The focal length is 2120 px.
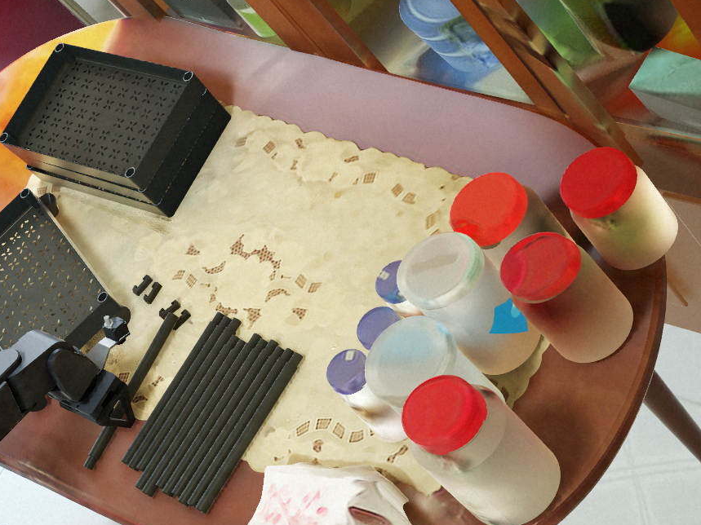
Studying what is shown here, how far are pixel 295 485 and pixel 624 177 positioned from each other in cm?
56.2

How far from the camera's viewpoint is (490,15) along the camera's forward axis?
2665mm

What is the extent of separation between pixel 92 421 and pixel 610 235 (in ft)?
2.525

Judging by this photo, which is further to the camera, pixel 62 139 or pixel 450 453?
pixel 62 139

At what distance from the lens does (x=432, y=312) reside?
255.3 centimetres

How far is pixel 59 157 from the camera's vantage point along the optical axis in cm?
327.1

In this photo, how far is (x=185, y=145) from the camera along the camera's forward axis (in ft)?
10.225

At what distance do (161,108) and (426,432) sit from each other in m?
0.922

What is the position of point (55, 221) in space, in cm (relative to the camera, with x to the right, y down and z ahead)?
(-44.4, -6.2, 319.2)

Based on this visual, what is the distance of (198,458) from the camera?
2836mm

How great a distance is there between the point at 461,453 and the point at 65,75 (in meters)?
1.177

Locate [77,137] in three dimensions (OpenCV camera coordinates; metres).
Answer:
(-0.414, -0.190, 3.215)

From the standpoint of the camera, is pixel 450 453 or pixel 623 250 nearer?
pixel 450 453

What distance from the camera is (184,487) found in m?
2.827

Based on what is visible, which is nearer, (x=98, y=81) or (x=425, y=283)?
(x=425, y=283)

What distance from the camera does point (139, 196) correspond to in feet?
10.198

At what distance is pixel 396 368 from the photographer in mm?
2538
